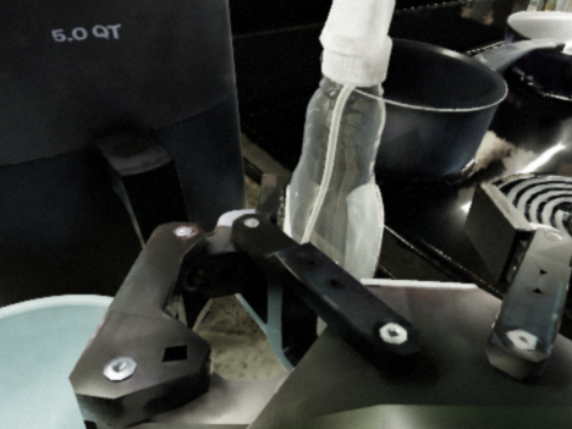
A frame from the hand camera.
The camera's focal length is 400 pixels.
> What's the camera depth reading for pixel column 374, row 276, in centimetres?
about 24.4 centimetres
> i need the depth for pixel column 405, row 165
Measure in centimetres.
about 38.5 centimetres
> Would you say pixel column 545, row 7 is behind pixel column 10, row 45, depth-wise, from the camera's view?
yes
> Find which of pixel column 487, row 383 and pixel column 447, row 84 lies farther from the camera.
pixel column 447, row 84
> I want to know how far pixel column 545, row 7 is from pixel column 10, row 45. Measure in centimetres.
about 99.8 centimetres
> Say how far pixel column 405, row 165 is from pixel column 487, row 383. Measure in centimetres.
about 33.2 centimetres
> Tell me how far it is between pixel column 374, row 276 and pixel column 553, row 248. Measure in centimetres.
about 13.9 centimetres
